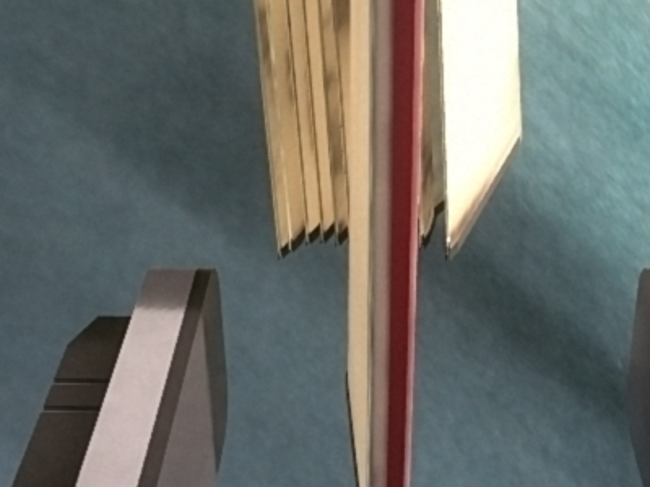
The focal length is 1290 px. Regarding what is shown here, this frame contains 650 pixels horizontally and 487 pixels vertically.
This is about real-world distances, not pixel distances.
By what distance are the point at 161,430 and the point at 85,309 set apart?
0.30 metres

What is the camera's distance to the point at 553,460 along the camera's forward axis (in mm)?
522

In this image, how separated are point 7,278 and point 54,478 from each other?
295mm

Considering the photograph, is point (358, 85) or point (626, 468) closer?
point (358, 85)

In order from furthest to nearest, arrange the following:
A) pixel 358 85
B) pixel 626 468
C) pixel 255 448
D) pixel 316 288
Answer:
pixel 626 468 → pixel 316 288 → pixel 255 448 → pixel 358 85

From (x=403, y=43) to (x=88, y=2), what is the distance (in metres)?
0.40

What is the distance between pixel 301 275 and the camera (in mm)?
486

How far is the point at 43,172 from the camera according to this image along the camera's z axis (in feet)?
1.42

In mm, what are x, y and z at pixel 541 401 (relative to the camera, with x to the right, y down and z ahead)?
(91, 66, 539)

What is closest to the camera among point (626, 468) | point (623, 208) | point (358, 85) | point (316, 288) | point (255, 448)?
point (358, 85)

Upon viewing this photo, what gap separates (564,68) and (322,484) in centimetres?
37.0

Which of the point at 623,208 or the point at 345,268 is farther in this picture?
the point at 623,208

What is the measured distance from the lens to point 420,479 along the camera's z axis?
1.530ft

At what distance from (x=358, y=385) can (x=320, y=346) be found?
0.33 metres

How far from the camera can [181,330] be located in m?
0.12

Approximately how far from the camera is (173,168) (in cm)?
47.3

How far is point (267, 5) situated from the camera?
16.5 centimetres

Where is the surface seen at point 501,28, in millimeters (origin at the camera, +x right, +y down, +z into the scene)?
(25, -31, 185)

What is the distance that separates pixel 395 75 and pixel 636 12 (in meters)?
0.77

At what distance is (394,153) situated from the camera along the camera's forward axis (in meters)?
0.12

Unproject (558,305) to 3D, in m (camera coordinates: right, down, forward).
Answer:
(0.106, 0.029, 0.587)

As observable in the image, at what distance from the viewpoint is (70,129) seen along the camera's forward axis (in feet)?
1.48
